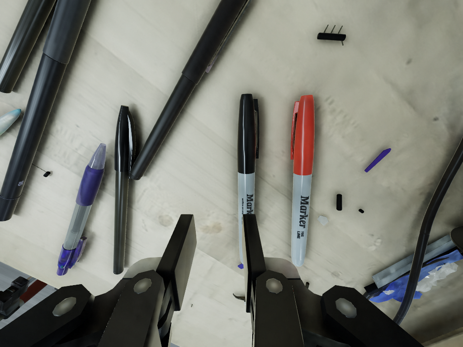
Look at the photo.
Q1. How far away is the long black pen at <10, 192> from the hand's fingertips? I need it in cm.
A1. Roughly 16.5 cm.

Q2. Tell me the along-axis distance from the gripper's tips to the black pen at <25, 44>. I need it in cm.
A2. Roughly 4.1 cm.

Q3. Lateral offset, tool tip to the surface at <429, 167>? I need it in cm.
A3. 15.1 cm to the right.

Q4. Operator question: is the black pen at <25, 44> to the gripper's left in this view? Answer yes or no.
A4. Yes.

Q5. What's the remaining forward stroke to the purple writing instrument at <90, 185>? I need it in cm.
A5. Roughly 3.5 cm.

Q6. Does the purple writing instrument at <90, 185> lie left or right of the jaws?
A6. Left.

